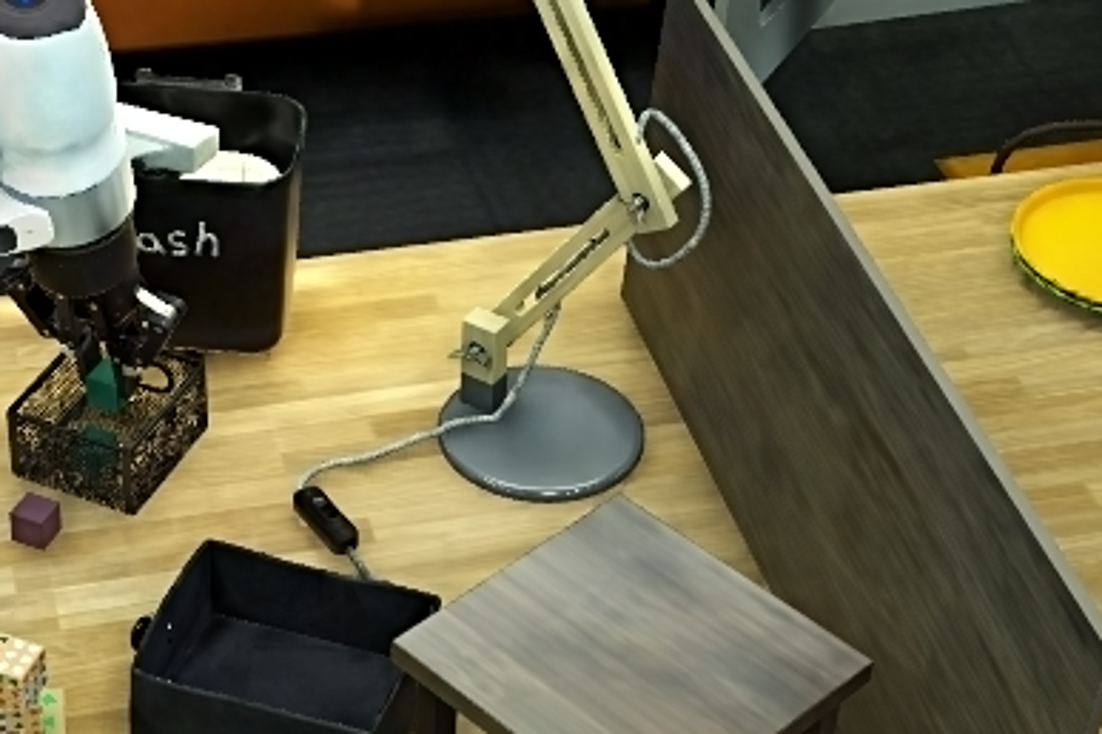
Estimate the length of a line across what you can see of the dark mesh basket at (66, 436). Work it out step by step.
Real size ≈ 15.0 cm
Edges: (8, 438), (207, 427)
Apparent size = √((207 - 8)² + (438 - 427)²) = 199 px
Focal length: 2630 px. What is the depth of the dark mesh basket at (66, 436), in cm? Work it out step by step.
Distance = focal length × real size / apparent size = 2630 × 15.0 / 199 = 198.2 cm
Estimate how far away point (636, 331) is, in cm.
200.8
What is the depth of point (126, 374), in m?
1.828
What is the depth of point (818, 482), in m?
1.679
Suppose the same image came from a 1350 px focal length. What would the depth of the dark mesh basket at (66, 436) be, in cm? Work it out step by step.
Distance = focal length × real size / apparent size = 1350 × 15.0 / 199 = 101.8 cm
